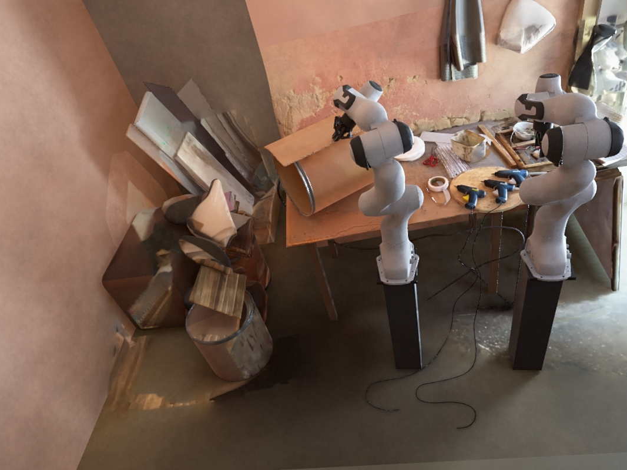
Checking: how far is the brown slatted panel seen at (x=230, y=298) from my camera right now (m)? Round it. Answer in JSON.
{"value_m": 2.4}
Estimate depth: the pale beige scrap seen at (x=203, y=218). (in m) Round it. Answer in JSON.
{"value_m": 2.7}
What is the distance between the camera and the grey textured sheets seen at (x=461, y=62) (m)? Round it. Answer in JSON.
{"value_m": 2.4}
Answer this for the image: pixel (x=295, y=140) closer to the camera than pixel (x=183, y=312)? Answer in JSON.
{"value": true}
